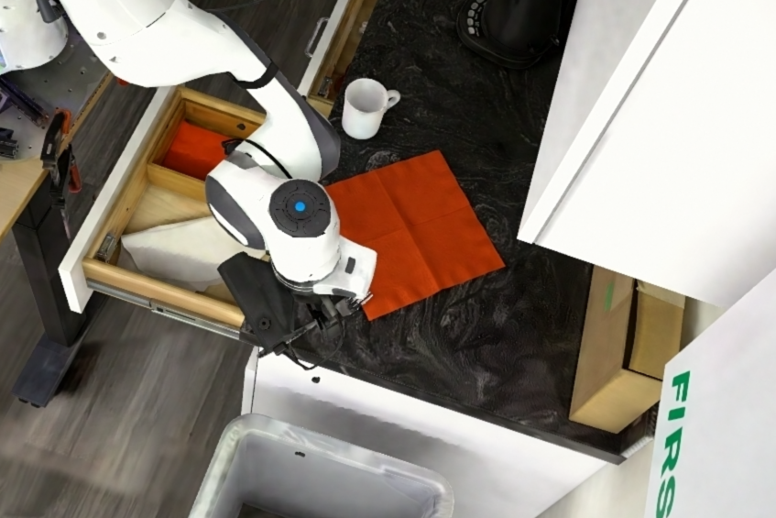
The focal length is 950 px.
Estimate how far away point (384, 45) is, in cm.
174.2
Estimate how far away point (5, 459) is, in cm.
205.8
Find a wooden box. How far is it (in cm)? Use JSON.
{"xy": [226, 121], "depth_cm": 171.5}
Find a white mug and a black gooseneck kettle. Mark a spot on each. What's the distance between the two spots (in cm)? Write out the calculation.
White mug: at (360, 104), depth ≈ 164.3 cm
Black gooseneck kettle: at (522, 13), depth ≈ 168.3 cm
Offset across the image ≈ 32.9 cm
Depth offset = 168.3 - 164.3 = 4.0 cm
Straight-line distance = sqrt(offset across the image^2 + depth offset^2) = sqrt(32.9^2 + 4.0^2) = 33.1 cm
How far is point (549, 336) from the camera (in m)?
1.517
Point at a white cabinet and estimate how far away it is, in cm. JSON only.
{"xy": [598, 70], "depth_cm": 88.8}
